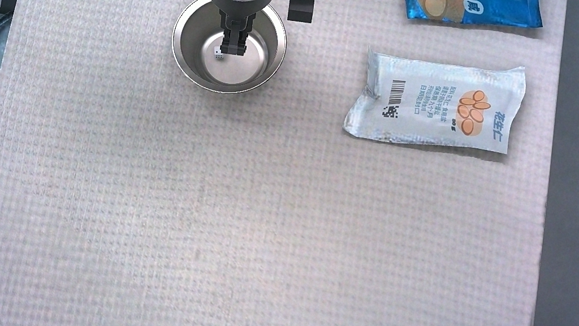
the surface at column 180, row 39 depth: 2.0 m
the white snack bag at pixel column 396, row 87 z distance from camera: 2.0 m
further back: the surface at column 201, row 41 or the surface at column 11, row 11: The surface at column 11, row 11
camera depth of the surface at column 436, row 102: 2.0 m
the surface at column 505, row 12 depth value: 2.0 m
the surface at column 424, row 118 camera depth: 2.0 m
